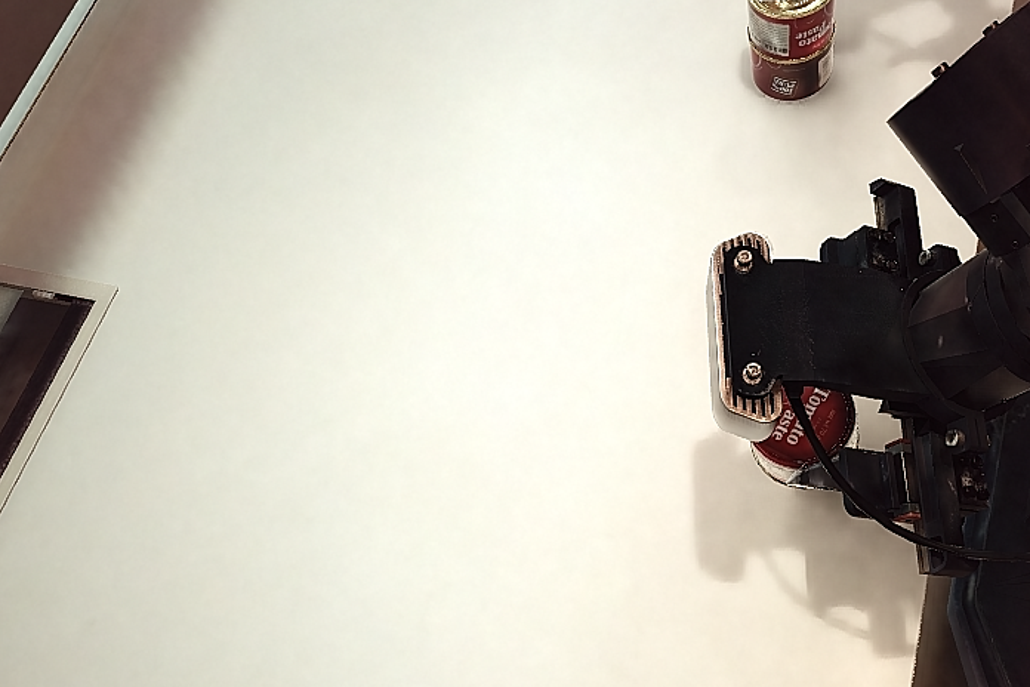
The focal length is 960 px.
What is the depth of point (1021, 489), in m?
1.108
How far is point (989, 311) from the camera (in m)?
0.332
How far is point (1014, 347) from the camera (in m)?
0.331
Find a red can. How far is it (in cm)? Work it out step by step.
Position in the image: (773, 70)
Endpoints: (752, 64), (832, 60)
Span in the image = sqrt((832 - 752)^2 + (64 - 60)^2) = 80 px
True span ≈ 5.1 cm
Depth = focal length * true span / span in the image = 960 * 5.1 / 80 = 61.2 cm
